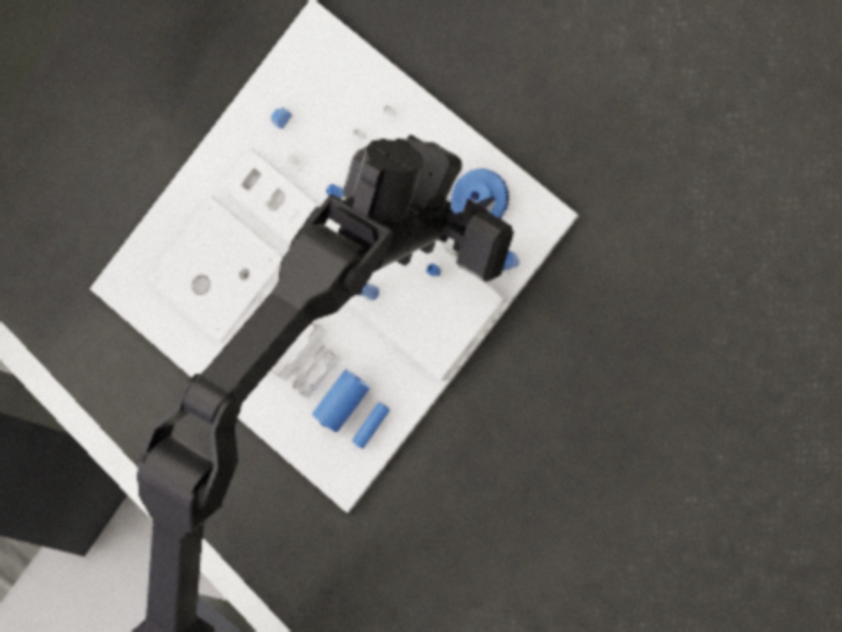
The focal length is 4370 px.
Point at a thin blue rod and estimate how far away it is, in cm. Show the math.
Location: (369, 429)
Opposite edges: (356, 445), (384, 405)
Size in pixels = sqrt((384 - 356)**2 + (445 - 405)**2) = 49 px
Actual size ~ 5.0 cm
Depth = focal length * actual size / size in pixels = 4370 * 5.0 / 49 = 445.9 cm
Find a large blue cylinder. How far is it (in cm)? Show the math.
Location: (349, 387)
Opposite edges: (322, 425), (358, 377)
Size in pixels = sqrt((358 - 322)**2 + (425 - 377)**2) = 60 px
Actual size ~ 6.1 cm
Depth = focal length * actual size / size in pixels = 4370 * 6.1 / 60 = 444.3 cm
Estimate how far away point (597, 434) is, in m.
4.378
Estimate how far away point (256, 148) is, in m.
4.546
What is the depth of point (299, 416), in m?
4.482
